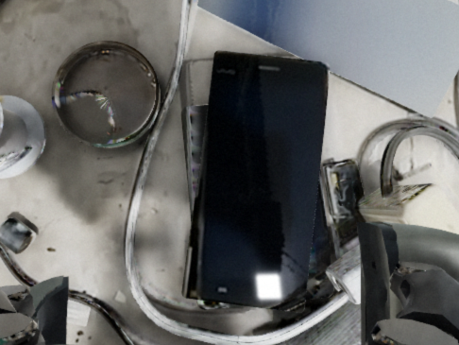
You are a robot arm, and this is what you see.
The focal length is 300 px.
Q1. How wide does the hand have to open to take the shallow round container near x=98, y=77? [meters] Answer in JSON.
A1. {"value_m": 0.06}

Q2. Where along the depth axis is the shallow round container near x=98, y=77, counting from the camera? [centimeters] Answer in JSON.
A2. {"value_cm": 18}

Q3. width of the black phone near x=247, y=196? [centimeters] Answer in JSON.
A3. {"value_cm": 7}

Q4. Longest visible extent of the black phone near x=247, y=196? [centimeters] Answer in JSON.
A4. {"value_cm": 14}

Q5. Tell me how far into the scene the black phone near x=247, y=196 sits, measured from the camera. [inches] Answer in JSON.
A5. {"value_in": 7}

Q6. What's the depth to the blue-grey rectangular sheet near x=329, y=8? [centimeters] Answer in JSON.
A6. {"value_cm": 18}

